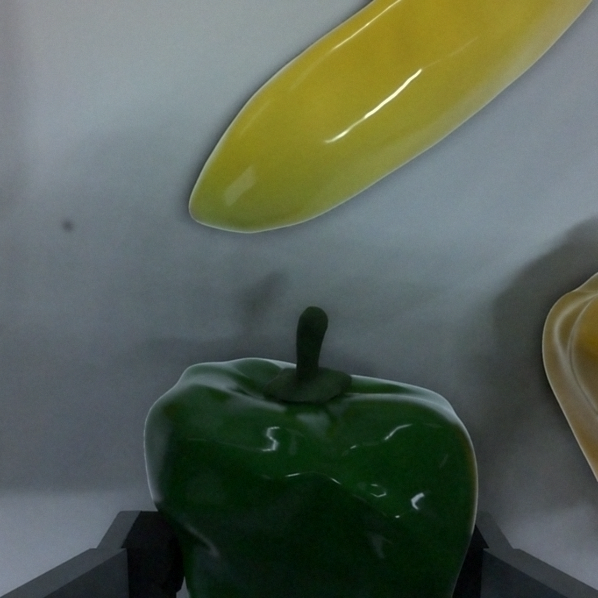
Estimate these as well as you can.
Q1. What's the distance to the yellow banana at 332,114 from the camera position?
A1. around 114 millimeters

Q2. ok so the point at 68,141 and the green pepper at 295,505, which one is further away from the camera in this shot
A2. the point at 68,141

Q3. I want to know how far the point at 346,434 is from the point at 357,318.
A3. around 58 millimeters

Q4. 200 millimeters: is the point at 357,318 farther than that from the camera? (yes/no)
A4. no

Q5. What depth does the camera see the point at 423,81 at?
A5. around 112 millimeters

